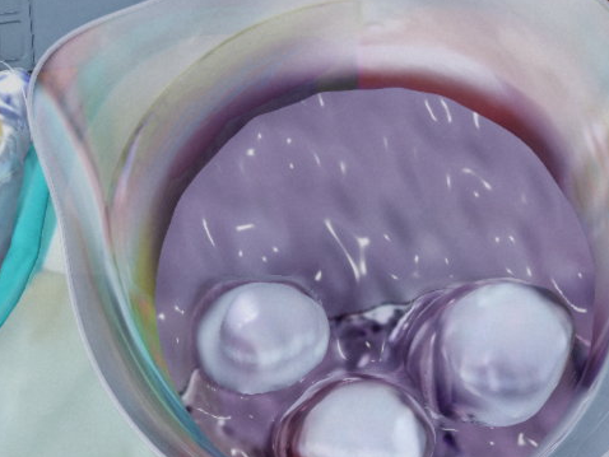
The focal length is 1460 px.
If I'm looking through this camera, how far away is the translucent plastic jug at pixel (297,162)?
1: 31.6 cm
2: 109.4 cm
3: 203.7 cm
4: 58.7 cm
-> 1
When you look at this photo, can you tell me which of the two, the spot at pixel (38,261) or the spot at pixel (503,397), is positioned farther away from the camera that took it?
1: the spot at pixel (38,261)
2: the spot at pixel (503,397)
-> 1
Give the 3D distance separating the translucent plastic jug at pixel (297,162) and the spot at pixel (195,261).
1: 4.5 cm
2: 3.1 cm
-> 2
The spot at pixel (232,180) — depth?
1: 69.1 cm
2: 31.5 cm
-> 2
